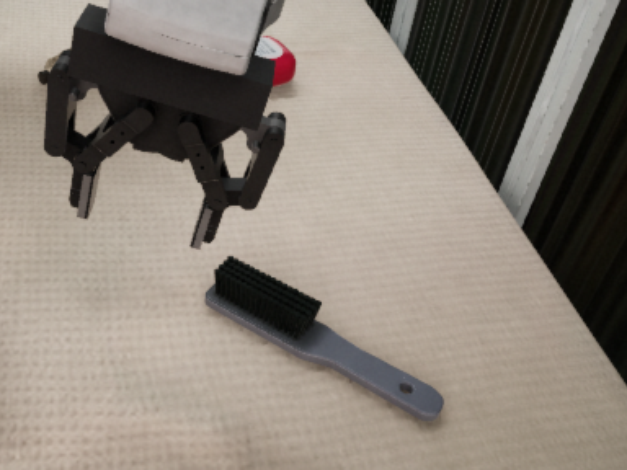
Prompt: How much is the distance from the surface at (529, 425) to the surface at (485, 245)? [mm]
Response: 211 millimeters

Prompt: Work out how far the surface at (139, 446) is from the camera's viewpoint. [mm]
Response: 512 millimeters

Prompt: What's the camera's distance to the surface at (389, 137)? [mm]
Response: 870 millimeters

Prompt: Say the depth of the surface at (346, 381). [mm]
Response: 585 millimeters

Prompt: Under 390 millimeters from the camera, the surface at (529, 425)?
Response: no

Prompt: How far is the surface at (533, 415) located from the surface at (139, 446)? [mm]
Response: 298 millimeters

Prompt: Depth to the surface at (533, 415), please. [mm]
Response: 589 millimeters

